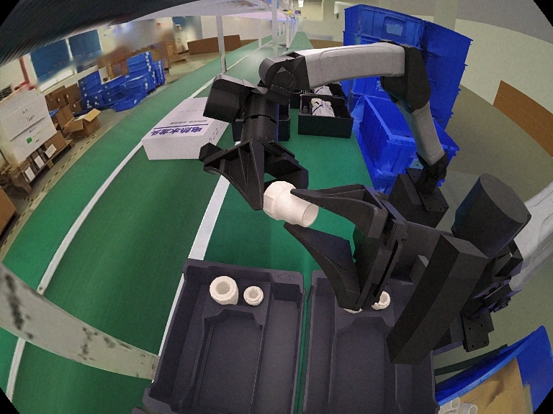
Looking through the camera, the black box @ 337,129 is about 30.3 inches away.
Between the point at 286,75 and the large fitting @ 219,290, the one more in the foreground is the point at 286,75.
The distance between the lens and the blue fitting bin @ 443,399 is 8.3 inches.
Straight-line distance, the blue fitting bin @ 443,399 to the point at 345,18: 69.4 inches.
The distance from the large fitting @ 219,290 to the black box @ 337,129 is 26.4 inches.
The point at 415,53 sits 10.4 inches from the camera.
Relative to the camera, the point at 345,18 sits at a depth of 41.5 inches.
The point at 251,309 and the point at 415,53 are 19.5 inches apart.
